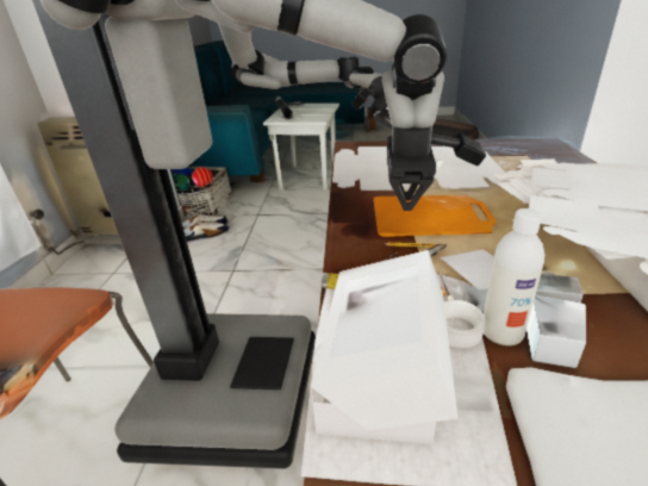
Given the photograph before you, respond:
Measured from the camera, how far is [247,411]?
110.8cm

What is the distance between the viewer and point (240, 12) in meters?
0.43

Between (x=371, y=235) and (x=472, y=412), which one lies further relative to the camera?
(x=371, y=235)

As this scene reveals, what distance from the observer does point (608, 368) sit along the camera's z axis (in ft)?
1.46

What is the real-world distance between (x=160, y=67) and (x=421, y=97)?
50.1 cm

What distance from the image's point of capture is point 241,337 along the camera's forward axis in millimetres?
1350

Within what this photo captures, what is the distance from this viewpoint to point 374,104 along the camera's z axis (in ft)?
3.39

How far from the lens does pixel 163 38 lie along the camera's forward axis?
0.74m

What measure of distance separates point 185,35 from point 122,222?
449 millimetres

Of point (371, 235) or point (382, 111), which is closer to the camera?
point (371, 235)

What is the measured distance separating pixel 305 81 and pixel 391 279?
2.798 ft

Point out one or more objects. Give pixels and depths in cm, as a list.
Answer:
- orange cutting board (429, 218): 77.7 cm
- white cutout (610, 189): 63.3 cm
- white towel (472, 441): 38.3 cm
- white bottle (500, 311): 46.3 cm
- small white box (550, 346): 44.2 cm

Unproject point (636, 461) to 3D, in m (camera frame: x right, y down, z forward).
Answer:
(0.282, 0.197, 0.337)

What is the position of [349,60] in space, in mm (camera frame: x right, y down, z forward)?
(76, -510, 1080)

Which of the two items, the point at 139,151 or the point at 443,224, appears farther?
the point at 139,151

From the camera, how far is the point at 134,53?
2.410ft

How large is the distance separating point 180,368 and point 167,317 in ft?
0.56

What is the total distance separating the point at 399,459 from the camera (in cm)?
37.5
